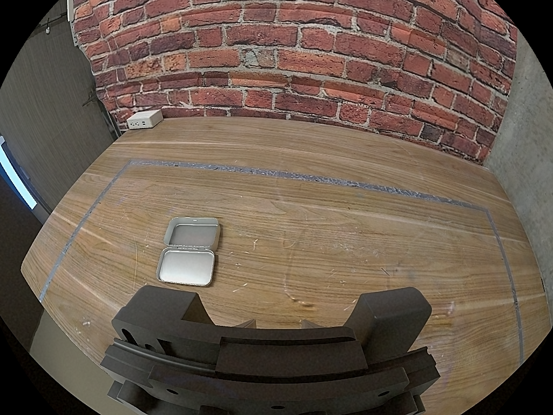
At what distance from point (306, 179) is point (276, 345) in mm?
404

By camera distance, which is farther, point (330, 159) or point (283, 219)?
point (330, 159)

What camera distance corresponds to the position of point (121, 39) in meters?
0.405

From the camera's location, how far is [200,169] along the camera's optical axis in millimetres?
452

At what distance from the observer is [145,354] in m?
0.034

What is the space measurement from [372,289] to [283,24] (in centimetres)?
62.5

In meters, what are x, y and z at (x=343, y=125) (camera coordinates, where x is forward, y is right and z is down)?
(0.586, 0.209, -0.254)

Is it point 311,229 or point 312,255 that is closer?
point 312,255

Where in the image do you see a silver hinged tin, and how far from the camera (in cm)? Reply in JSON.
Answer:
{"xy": [184, 248], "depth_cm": 30.5}

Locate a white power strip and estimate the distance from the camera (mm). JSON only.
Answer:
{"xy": [150, 116], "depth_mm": 594}

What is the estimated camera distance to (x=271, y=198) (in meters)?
0.392

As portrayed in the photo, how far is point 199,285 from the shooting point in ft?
0.893

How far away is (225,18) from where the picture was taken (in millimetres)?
383

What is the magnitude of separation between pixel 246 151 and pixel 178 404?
19.84 inches

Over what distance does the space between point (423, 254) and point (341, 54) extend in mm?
505

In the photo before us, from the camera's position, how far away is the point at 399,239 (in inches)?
12.88

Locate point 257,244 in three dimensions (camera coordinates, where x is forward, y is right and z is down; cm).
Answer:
(32.8, -3.1, 5.9)

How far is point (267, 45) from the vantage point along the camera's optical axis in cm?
43.3

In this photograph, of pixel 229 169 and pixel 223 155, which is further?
pixel 223 155
